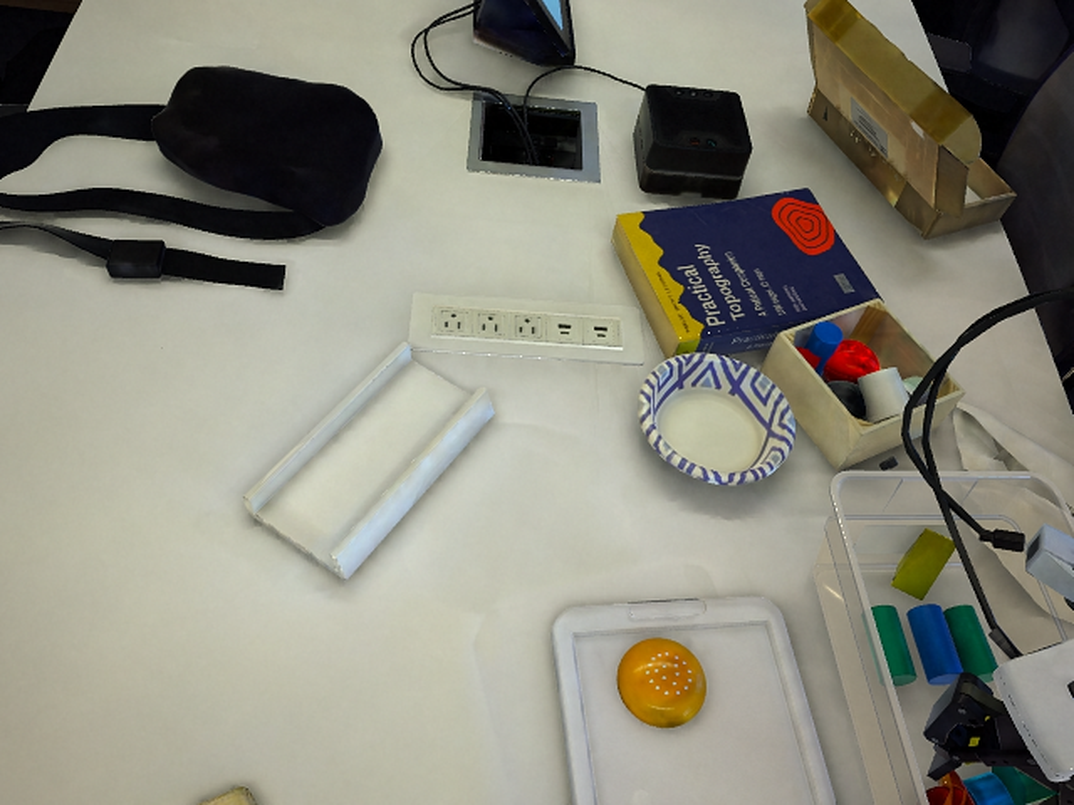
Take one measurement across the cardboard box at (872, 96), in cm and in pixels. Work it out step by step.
Real size ≈ 32.6 cm
Edge pixels: (807, 26), (989, 222)
Size in pixels = √((989 - 807)² + (222 - 26)²) = 267 px
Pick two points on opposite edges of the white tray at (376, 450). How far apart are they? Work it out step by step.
Real size ≈ 11.1 cm
Edge pixels: (327, 415), (419, 497)
Size in pixels = √((419 - 327)² + (497 - 415)²) = 123 px
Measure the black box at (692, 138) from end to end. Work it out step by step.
Real size ≈ 13.6 cm
Edge pixels: (688, 195), (697, 88)
Size in pixels = √((697 - 688)² + (195 - 88)²) = 107 px
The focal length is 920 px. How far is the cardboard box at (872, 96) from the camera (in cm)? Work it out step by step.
Depth = focal length · real size / size in pixels = 920 · 32.6 / 267 = 112.3 cm
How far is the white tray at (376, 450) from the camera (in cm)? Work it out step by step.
Depth = focal length · real size / size in pixels = 920 · 11.1 / 123 = 83.0 cm
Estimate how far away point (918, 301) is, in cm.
104.8
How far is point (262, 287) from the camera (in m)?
0.943
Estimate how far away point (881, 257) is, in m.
1.085
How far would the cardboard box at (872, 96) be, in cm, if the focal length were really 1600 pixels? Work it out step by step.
Depth = focal length · real size / size in pixels = 1600 · 32.6 / 267 = 195.4 cm
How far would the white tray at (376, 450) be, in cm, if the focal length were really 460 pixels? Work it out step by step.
Depth = focal length · real size / size in pixels = 460 · 11.1 / 123 = 41.5 cm
